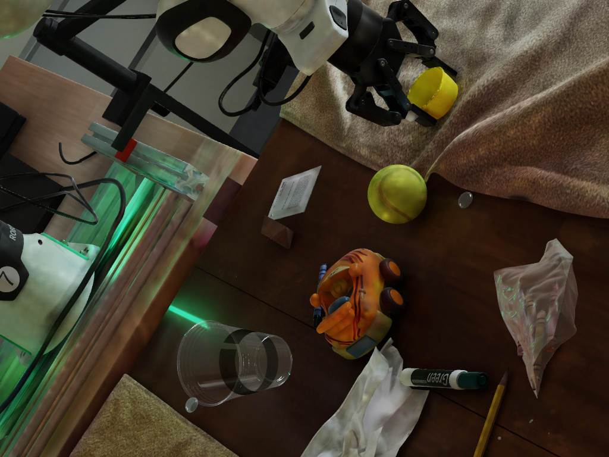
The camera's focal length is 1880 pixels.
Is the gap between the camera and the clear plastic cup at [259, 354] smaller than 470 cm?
Yes.
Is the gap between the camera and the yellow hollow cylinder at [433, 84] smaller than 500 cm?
Yes.
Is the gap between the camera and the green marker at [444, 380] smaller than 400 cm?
Yes.
